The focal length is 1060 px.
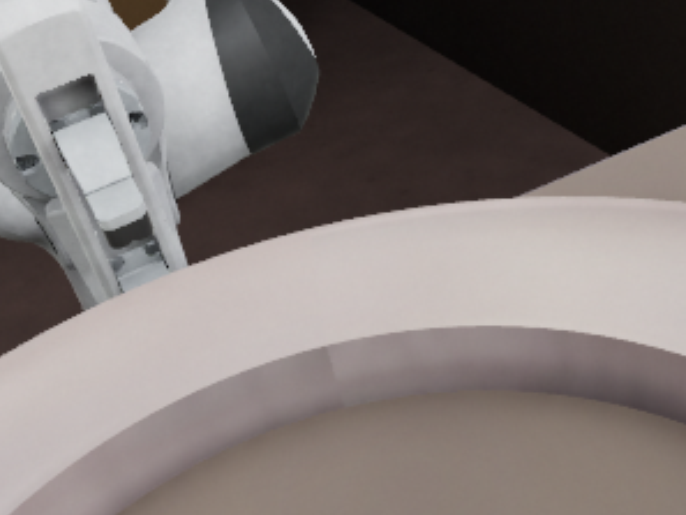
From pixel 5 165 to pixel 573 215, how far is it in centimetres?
26.5

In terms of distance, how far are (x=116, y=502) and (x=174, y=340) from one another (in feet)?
0.180

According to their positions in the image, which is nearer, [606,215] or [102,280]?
[606,215]

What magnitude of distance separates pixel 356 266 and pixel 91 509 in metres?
0.115

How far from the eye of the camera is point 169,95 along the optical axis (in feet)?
1.873

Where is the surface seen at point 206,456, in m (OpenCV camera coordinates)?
(-0.043, 0.062, 0.334)

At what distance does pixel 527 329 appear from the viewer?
31.2 centimetres

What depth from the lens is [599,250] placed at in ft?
1.101

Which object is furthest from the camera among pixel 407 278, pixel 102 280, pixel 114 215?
pixel 102 280

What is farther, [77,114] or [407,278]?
[77,114]

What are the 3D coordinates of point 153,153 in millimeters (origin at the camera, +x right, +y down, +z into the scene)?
(-93, -51, 518)

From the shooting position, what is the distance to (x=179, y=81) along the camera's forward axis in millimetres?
571

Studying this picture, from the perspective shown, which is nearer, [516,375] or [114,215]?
[516,375]

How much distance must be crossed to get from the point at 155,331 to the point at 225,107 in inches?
9.79

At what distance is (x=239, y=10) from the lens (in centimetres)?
57.4

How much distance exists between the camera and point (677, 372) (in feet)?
0.957

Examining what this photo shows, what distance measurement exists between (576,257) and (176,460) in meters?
0.140

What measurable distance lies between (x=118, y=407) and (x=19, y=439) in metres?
0.031

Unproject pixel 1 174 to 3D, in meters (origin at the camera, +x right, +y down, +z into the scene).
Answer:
(-0.156, -0.038, 0.485)

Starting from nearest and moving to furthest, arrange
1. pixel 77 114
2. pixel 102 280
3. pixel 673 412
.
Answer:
pixel 673 412 → pixel 77 114 → pixel 102 280

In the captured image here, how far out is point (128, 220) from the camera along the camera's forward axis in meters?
0.379

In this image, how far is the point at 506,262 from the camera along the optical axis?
34.2cm

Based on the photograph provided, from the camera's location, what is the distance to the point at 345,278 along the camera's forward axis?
0.355m
